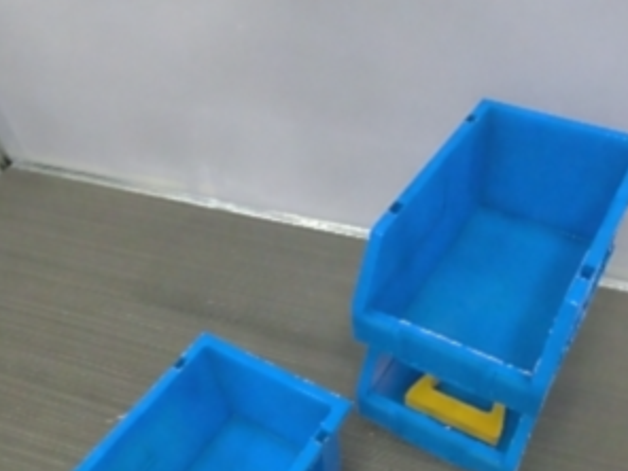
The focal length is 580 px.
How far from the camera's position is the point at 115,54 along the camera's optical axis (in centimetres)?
78.3

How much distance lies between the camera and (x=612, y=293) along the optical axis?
0.635m

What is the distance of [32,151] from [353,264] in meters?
0.581

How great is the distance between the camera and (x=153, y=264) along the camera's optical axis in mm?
753

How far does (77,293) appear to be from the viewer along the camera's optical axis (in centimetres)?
72.6

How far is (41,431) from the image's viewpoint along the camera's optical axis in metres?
0.582

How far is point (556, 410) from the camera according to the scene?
533 millimetres

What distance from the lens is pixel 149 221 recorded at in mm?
818

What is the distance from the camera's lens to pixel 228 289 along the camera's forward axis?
70.5 centimetres

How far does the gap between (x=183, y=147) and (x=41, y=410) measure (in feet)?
1.298

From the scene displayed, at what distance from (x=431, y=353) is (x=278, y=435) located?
205mm

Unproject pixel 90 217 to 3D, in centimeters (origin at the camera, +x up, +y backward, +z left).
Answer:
(1.7, -83.8, 30.4)

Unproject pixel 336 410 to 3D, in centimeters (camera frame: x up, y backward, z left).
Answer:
(-13.7, -43.5, -1.8)

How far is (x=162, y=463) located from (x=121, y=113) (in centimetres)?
52.0

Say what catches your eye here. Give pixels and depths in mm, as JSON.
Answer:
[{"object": "yellow wedge shaped block", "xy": [486, 427], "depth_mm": 508}, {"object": "blue bin", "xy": [255, 446], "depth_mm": 538}]
